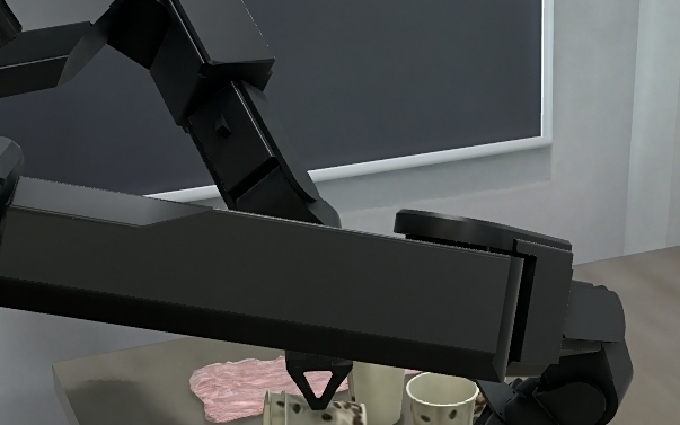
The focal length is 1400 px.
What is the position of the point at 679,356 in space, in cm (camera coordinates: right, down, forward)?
(42.6, 18.1, 174.0)

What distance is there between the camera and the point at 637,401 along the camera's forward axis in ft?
5.368

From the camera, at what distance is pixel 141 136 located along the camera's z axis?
2.162 meters

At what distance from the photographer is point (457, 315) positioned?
2.961ft

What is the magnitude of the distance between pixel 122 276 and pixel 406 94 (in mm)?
1452

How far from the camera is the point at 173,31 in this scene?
142.5 cm

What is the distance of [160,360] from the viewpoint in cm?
176.1

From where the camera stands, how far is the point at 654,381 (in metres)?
1.681

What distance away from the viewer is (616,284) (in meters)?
1.945

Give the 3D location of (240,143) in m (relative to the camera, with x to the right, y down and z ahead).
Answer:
(-0.097, -0.067, 1.386)

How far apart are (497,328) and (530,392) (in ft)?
1.010

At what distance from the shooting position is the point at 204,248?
2.923 feet

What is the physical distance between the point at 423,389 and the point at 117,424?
0.362m

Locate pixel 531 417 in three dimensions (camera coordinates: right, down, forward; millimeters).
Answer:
(164, 176, 1191)

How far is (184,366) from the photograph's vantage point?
1.743 meters
